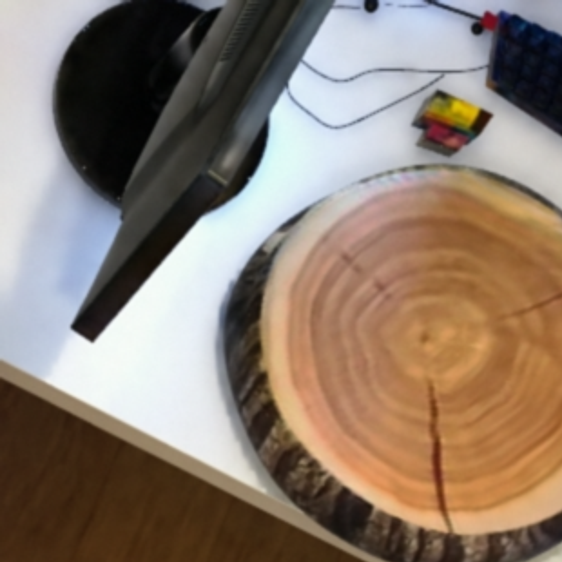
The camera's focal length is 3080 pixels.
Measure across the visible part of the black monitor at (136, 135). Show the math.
Actual size ≈ 18.3 cm
Opposite edges: (52, 97), (246, 186)
Size in pixels = √((246 - 52)² + (186 - 97)²) = 213 px
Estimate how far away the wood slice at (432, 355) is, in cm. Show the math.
Actual size ≈ 35.9 cm
Opposite edges: (343, 187), (538, 555)
Size in pixels = √((538 - 343)² + (555 - 187)²) = 416 px
Distance from the camera = focal length × actual size / size in pixels = 3080 × 35.9 / 416 = 265.8 cm
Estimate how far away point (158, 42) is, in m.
2.675
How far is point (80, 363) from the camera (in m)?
2.561
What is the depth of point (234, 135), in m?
2.195
